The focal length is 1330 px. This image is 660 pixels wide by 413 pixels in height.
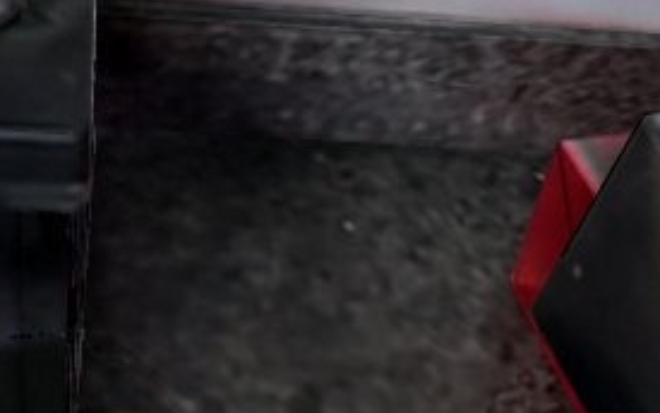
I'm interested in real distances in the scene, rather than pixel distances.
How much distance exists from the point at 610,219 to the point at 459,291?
10.4cm

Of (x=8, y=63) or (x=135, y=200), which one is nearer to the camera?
(x=8, y=63)

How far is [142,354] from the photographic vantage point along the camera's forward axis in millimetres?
384

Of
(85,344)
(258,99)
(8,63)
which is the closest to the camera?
(8,63)

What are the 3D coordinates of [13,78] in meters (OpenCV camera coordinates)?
(-0.055, -0.023, 0.229)

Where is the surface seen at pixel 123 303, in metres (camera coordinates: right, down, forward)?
(-0.062, 0.029, 0.396)

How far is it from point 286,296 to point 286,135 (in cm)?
7.3

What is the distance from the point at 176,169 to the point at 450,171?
0.094 meters

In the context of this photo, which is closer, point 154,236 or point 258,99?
point 154,236

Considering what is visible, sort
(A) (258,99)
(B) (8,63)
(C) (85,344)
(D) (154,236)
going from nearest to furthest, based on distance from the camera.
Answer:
(B) (8,63) → (C) (85,344) → (D) (154,236) → (A) (258,99)

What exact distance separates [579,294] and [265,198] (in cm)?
14.0

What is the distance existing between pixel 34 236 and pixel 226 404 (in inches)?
5.39

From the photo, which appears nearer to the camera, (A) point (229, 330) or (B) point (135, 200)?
(A) point (229, 330)

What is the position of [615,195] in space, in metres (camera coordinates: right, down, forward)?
(0.067, -0.003, 0.322)

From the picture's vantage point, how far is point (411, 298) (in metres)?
0.415

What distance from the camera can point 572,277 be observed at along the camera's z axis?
1.072ft

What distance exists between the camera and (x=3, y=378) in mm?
277

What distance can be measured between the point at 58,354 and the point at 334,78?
0.625 feet

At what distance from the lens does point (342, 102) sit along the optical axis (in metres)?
0.450

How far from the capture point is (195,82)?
1.441ft

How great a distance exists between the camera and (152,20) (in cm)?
42.0

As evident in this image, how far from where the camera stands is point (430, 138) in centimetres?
46.4

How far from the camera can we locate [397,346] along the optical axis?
1.312 feet
